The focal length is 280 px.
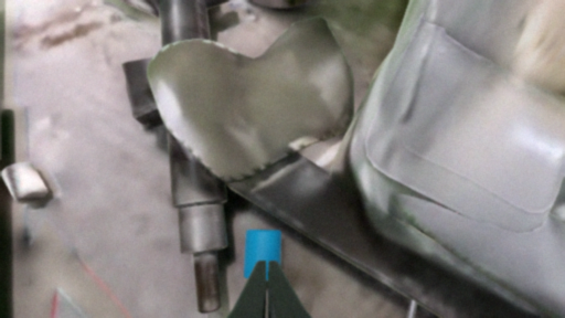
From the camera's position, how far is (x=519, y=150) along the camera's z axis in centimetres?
8.8

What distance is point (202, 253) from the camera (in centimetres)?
11.8

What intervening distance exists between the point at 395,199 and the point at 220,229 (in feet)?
0.235

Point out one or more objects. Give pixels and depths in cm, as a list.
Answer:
- grey curved sheet (289,97): 13.7 cm
- small socket (16,177): 12.6 cm

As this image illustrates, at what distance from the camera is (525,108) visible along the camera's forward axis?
0.300 feet

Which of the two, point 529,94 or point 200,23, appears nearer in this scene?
point 529,94

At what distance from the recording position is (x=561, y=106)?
9.3 cm

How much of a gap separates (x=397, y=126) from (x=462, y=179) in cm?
2.5

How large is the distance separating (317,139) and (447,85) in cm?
6.3

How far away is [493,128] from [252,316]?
0.090 metres

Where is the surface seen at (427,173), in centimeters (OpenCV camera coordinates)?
(4.5, 0.5, 8.7)

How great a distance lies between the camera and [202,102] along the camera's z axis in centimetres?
11.7

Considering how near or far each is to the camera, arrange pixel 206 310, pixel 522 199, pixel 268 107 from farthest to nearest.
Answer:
pixel 268 107
pixel 206 310
pixel 522 199

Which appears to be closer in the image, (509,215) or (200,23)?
(509,215)

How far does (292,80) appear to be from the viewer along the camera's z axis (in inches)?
5.49

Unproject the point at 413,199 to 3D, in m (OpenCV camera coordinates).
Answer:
(0.045, 0.014, 0.097)

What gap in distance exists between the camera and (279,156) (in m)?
0.130

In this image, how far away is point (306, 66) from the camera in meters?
0.142
